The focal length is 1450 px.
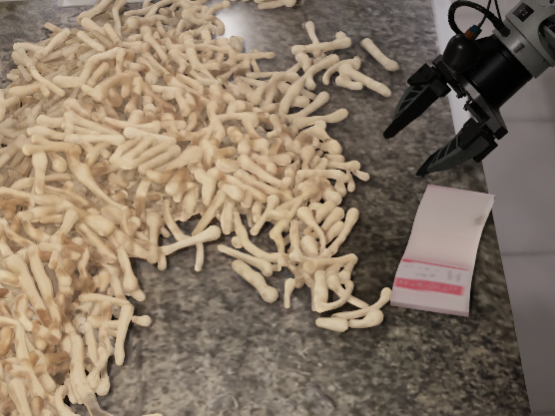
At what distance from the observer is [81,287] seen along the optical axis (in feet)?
5.978

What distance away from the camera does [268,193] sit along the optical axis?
193.0 cm

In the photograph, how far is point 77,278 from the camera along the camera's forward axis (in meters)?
1.826

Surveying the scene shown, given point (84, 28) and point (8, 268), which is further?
point (84, 28)

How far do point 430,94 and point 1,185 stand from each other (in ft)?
2.014

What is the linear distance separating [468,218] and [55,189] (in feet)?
1.781

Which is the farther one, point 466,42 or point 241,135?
point 241,135

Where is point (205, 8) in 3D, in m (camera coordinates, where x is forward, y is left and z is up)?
(2.265, 0.113, 0.312)

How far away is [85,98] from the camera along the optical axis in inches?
81.50

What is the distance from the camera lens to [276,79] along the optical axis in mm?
2109

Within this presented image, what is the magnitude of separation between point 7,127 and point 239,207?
1.256 ft

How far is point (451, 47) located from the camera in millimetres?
1618

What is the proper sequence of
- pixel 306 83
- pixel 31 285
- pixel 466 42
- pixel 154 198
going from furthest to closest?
1. pixel 306 83
2. pixel 154 198
3. pixel 31 285
4. pixel 466 42

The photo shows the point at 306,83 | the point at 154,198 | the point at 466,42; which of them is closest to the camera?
the point at 466,42

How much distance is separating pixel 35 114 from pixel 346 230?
1.618 feet

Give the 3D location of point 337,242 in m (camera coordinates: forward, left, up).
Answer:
(1.883, -0.078, -0.045)

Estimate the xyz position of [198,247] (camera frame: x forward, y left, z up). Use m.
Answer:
(1.892, 0.103, -0.052)

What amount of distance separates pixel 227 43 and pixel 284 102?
0.526 feet

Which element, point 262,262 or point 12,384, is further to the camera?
point 262,262

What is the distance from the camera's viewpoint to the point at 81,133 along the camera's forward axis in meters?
1.944

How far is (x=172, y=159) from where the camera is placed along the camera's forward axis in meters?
1.949

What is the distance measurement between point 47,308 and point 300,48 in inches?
24.08

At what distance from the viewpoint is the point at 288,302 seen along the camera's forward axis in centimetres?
181.7
